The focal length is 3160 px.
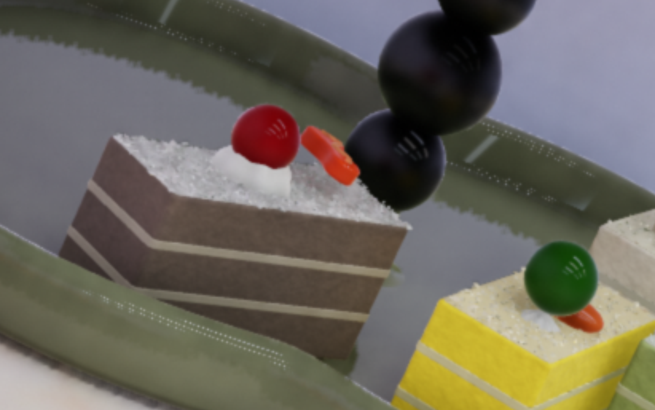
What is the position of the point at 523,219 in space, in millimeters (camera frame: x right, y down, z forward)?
(51, 4, 816)

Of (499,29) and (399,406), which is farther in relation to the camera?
(499,29)

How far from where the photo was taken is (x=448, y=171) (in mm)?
827

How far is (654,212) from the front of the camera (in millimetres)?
749

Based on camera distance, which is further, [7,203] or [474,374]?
[7,203]

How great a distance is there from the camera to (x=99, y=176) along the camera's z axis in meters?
0.63

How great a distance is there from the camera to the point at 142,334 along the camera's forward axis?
2.003 ft

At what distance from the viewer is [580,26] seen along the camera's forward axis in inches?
35.35

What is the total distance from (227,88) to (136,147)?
18.2 cm

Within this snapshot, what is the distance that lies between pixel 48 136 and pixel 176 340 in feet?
0.40

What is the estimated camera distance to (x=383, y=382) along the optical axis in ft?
2.18

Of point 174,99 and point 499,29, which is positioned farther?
point 174,99

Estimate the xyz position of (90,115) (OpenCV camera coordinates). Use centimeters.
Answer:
(-5.6, -2.1, 74.6)

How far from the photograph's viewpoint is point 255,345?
61.7 centimetres

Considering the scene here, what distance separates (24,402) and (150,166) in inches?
2.33

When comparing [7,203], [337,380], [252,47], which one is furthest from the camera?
[252,47]

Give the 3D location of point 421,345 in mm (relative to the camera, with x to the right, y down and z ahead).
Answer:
(19, 28, 629)

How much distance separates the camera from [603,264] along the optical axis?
724 mm

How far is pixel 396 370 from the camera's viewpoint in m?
0.67

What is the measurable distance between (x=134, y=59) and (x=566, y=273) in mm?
203

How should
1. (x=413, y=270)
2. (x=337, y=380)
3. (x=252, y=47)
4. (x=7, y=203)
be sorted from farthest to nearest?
1. (x=252, y=47)
2. (x=413, y=270)
3. (x=7, y=203)
4. (x=337, y=380)

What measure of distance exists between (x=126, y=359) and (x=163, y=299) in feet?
0.07
